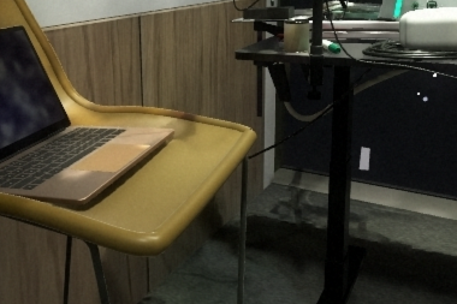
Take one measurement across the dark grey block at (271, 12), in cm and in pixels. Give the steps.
Actual span ≈ 13.3 cm
Opposite edges: (243, 14), (294, 12)
Apparent span = √((294 - 243)² + (14 - 12)²) = 51 px
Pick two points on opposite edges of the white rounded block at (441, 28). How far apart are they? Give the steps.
Actual span ≈ 8.4 cm
Opposite edges: (441, 8), (441, 50)
Apparent span = 50 - 8 = 42 px
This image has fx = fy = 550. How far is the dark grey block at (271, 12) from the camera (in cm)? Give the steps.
Distance from the camera = focal length · actual span / apparent span = 550 · 13.3 / 51 = 143.4 cm
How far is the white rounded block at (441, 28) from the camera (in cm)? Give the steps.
Distance from the camera = focal length · actual span / apparent span = 550 · 8.4 / 42 = 110.0 cm
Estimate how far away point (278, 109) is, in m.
2.690
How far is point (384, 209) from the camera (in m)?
2.329
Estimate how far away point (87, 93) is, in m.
1.399
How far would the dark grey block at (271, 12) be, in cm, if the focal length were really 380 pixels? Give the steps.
Distance from the camera = focal length · actual span / apparent span = 380 · 13.3 / 51 = 99.1 cm
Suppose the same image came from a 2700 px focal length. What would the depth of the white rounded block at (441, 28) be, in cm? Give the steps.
Distance from the camera = focal length · actual span / apparent span = 2700 · 8.4 / 42 = 540.0 cm
